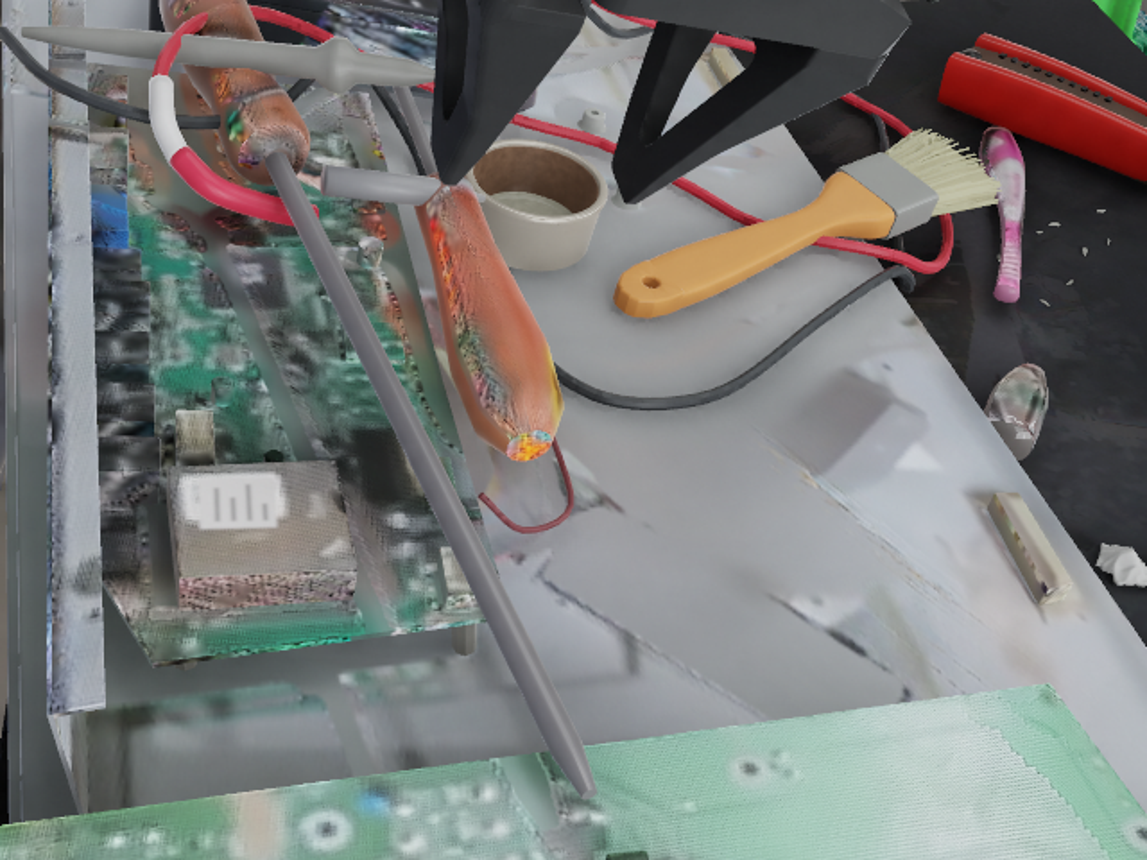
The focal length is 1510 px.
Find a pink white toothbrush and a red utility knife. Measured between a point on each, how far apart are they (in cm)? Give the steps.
Pink white toothbrush: at (1006, 162), depth: about 60.2 cm
Red utility knife: at (1000, 68), depth: about 63.1 cm
Difference across the image: about 4.5 cm
Depth difference = 63.1 - 60.2 = 2.9 cm
Distance = sqrt(difference across the image^2 + depth difference^2) = sqrt(4.5^2 + 2.9^2) = 5.4 cm
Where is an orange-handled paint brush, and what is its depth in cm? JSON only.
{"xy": [861, 187], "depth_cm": 53.4}
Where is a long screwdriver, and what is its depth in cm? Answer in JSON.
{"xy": [253, 146], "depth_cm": 41.5}
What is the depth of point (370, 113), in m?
0.499
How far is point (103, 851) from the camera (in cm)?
27.0
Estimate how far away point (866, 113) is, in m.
0.647
